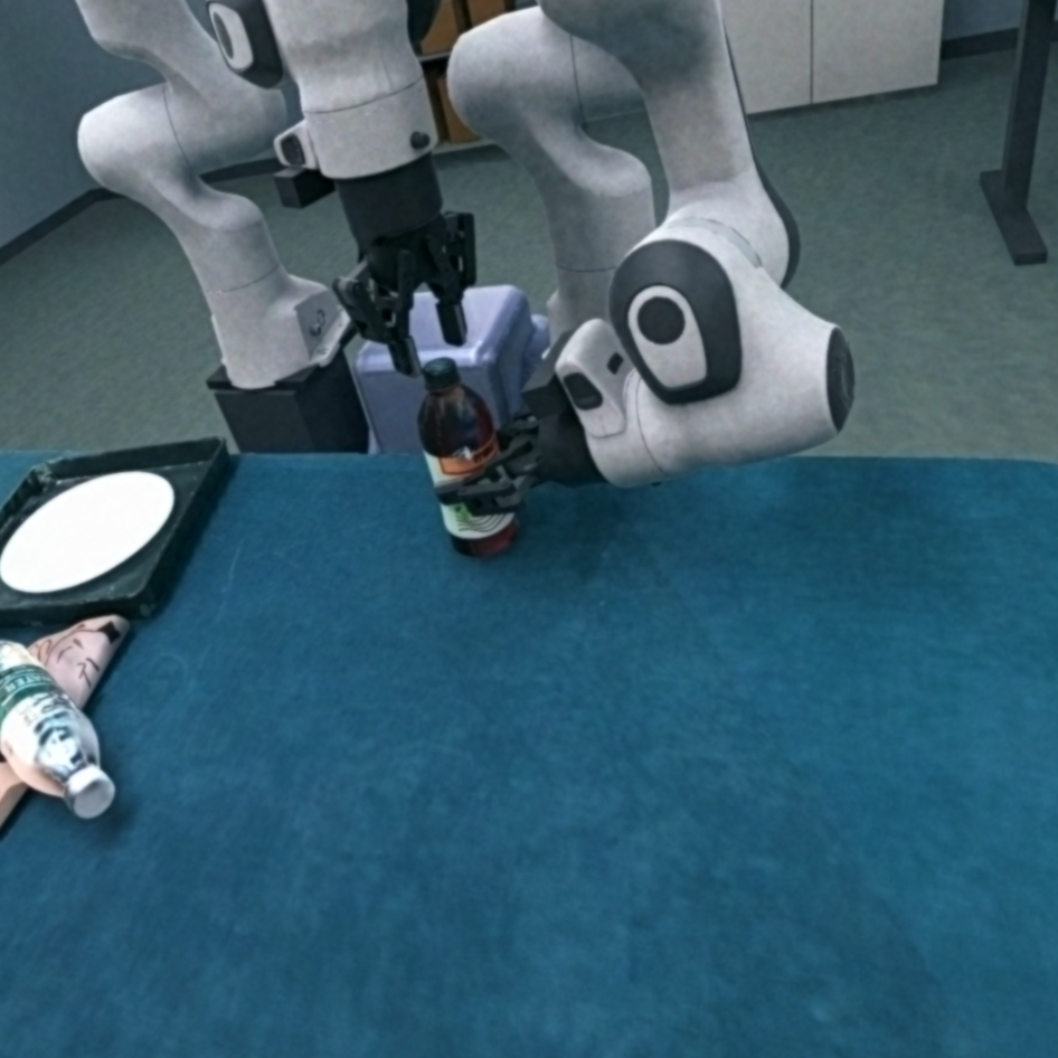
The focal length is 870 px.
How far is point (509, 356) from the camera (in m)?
1.135
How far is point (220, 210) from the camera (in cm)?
109.6
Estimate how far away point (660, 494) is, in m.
0.825
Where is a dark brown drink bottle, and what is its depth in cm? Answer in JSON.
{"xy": [453, 425], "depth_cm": 73.6}
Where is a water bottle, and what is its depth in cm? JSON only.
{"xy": [38, 721], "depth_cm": 68.9}
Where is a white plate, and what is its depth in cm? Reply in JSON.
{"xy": [105, 529], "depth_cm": 101.6}
